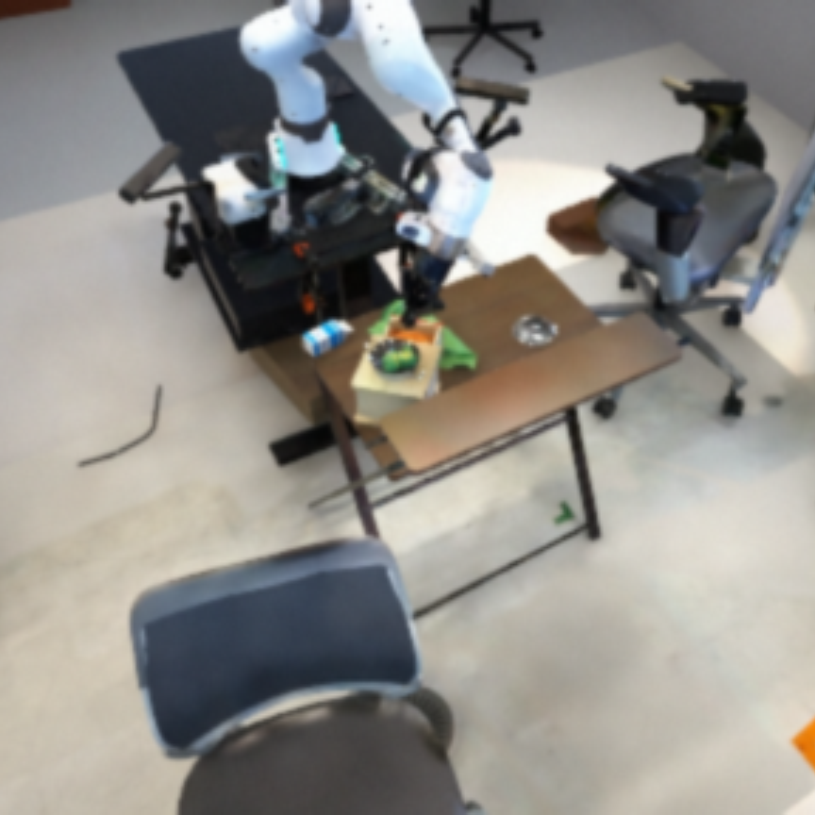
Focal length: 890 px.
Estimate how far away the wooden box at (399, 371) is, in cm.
176.9
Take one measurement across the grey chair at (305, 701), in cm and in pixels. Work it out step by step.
Real size: about 44.7 cm
Edges: (156, 739), (421, 673)
Size in pixels = sqrt((421 - 156)^2 + (739 - 673)^2) = 273 px
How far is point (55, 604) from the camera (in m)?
2.314
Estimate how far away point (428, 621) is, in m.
2.307
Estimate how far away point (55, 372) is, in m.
2.878
